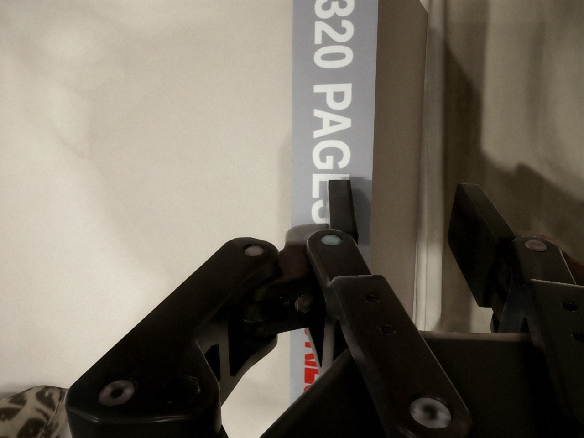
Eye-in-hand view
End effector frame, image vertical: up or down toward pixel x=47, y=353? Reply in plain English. It has to go down to point at pixel x=47, y=353.
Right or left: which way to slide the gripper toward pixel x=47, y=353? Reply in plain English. Left, I think.
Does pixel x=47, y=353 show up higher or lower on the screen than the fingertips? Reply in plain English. Pixel x=47, y=353 is lower in the 2D image.
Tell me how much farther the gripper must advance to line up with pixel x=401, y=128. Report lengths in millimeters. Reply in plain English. 47 millimetres forward.
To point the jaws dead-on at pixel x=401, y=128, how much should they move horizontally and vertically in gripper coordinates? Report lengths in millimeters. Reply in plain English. Aligning the claw with pixel x=401, y=128 in the end effector's frame takes 7 millimetres right and 12 millimetres up.
